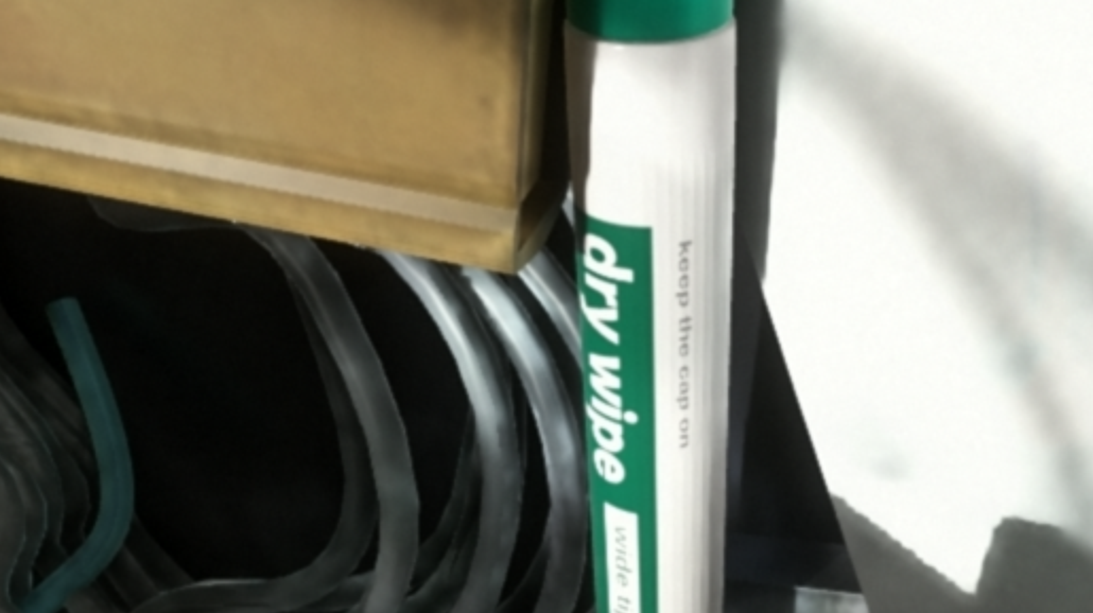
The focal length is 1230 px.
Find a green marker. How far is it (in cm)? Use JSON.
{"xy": [654, 611], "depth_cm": 15.8}
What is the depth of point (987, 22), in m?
0.116
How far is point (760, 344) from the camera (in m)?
0.182
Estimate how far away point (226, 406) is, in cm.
21.4
